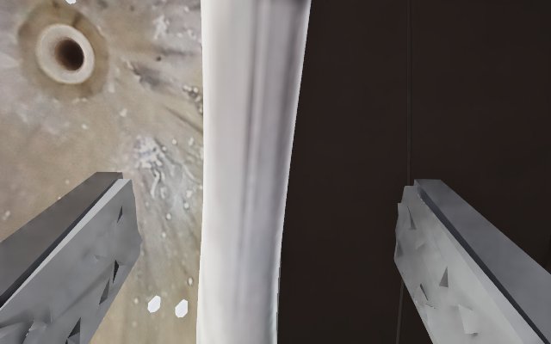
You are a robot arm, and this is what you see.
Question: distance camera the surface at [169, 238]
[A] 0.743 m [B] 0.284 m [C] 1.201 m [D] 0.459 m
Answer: [B] 0.284 m

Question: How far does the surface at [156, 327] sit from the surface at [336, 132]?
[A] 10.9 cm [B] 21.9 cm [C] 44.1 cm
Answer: [B] 21.9 cm

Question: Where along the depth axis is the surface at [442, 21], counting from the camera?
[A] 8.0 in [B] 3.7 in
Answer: [B] 3.7 in

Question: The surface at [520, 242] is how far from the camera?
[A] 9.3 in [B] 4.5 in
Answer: [B] 4.5 in

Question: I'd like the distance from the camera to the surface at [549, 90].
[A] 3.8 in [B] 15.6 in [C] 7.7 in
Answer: [A] 3.8 in

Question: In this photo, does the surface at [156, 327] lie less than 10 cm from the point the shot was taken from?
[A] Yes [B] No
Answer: [B] No

